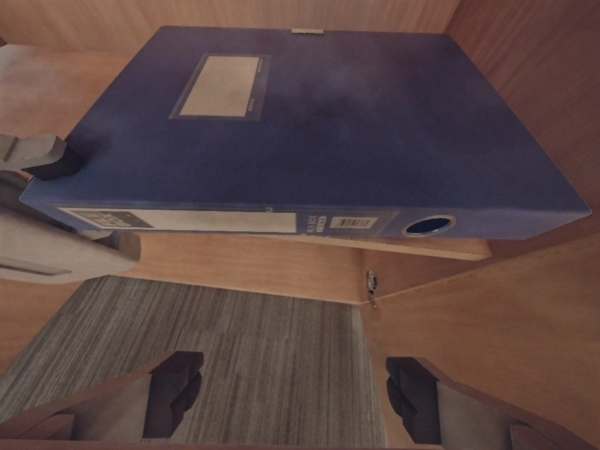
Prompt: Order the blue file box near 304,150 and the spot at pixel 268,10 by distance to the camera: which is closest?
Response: The blue file box near 304,150.

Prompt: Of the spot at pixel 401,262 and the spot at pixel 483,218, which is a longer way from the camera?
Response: The spot at pixel 401,262.

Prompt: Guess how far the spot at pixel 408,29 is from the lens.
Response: 11.9 in.

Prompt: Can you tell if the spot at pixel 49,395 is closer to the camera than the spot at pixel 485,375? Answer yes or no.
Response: No.

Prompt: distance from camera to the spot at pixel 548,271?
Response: 5.5 in.

